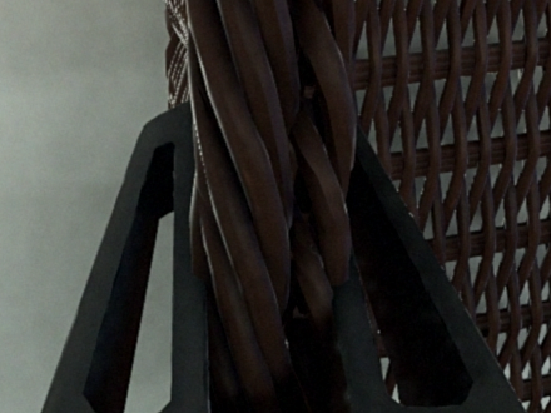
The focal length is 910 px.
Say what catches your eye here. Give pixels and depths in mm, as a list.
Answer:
- dark brown basket (249, 41): 81 mm

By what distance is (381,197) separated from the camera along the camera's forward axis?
0.349 feet

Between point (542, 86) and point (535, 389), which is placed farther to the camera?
point (535, 389)

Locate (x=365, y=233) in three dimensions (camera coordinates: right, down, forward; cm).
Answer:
(1.1, 0.3, 11.3)

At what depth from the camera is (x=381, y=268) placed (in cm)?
10.8

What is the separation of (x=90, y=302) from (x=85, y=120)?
0.420ft

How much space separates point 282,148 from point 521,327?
0.150 meters

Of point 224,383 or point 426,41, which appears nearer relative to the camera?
point 224,383

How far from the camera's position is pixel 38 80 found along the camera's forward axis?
206 mm

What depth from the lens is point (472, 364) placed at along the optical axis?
85 millimetres

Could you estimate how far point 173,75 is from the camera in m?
0.172

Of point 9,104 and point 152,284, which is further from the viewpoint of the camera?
point 152,284

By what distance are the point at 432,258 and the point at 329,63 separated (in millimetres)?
26

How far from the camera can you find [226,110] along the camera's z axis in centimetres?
8.2

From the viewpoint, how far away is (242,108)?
0.083 metres

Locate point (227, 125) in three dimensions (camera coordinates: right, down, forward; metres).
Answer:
(-0.004, -0.007, 0.083)

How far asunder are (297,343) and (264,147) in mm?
23

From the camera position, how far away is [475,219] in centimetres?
25.8
